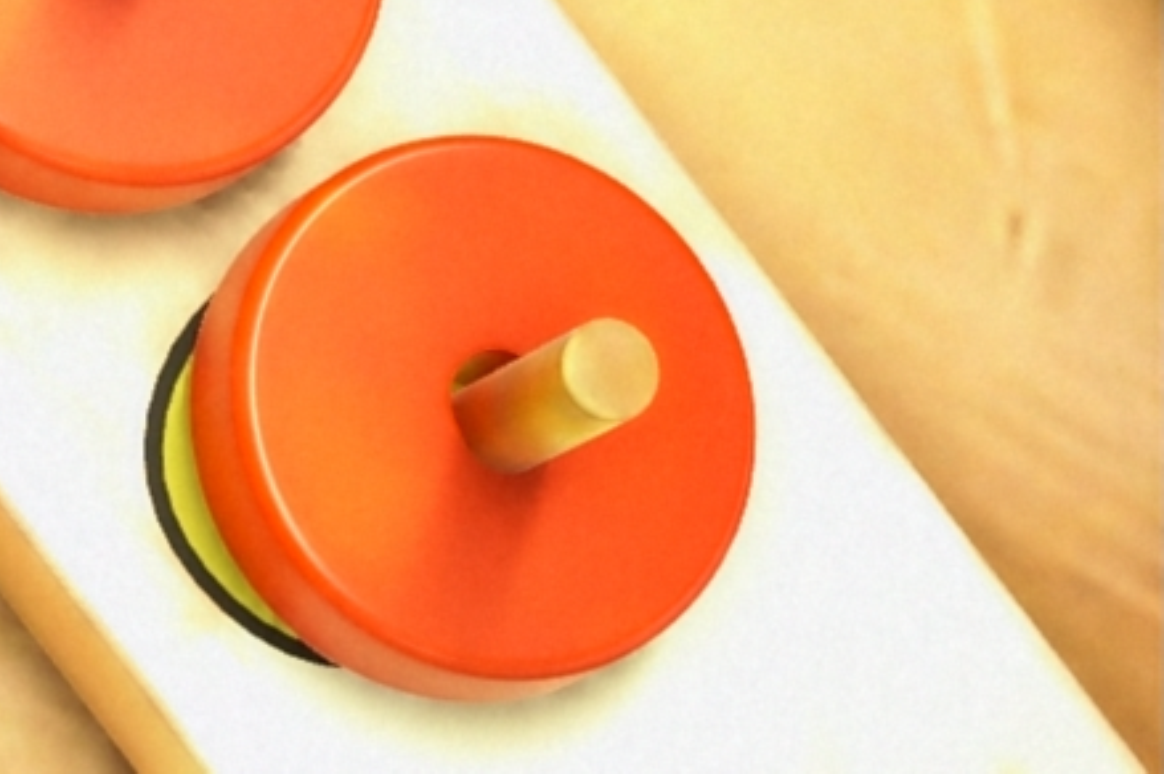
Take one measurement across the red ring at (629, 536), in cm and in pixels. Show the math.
Real size ~ 3.6 cm
Edge pixels: (341, 170), (603, 667)
Apparent size = sqrt((603 - 341)**2 + (667 - 170)**2) = 562 px
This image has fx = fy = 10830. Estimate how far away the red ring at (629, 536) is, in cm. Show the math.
Distance from the camera = focal length * real size / apparent size = 10830 * 3.6 / 562 = 69.4 cm
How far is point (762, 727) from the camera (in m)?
0.713
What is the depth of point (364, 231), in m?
0.703
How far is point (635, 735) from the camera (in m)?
0.710
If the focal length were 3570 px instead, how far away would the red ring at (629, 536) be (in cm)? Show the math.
Distance from the camera = focal length * real size / apparent size = 3570 * 3.6 / 562 = 22.9 cm
